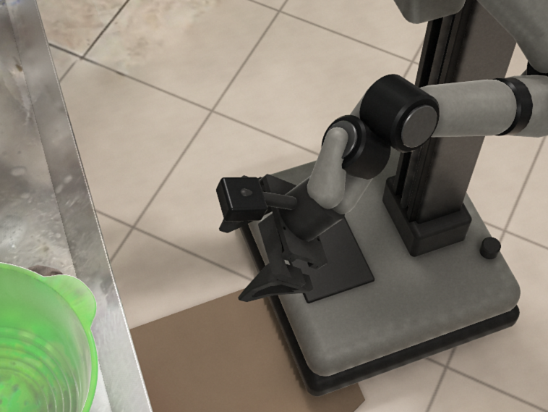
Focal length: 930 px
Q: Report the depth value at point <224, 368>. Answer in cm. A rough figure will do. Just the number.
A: 198
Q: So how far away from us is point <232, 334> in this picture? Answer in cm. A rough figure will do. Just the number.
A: 202
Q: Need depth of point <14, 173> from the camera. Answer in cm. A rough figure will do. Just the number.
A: 112
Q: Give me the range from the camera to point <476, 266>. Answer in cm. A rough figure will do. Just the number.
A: 191
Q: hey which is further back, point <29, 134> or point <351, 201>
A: point <29, 134>
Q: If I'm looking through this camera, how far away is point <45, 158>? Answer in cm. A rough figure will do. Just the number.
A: 114
